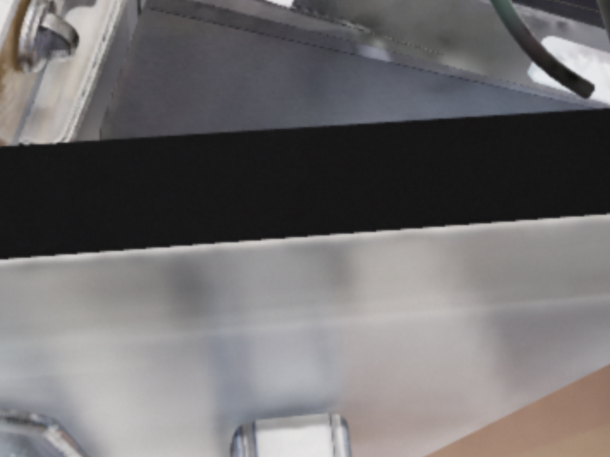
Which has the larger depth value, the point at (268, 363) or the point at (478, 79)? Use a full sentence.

Ranking the point at (268, 363) and the point at (478, 79) by depth, the farther comes out as the point at (478, 79).

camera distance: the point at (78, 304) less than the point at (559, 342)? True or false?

true

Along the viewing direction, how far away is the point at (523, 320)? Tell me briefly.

The point at (523, 320) is at a depth of 9.9 cm.

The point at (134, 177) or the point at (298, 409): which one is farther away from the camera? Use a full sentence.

Of the point at (134, 177) and the point at (298, 409), the one with the larger depth is the point at (298, 409).

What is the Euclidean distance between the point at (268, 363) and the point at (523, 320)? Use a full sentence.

The direct distance between the point at (268, 363) and the point at (523, 320) works out to 2.8 cm.

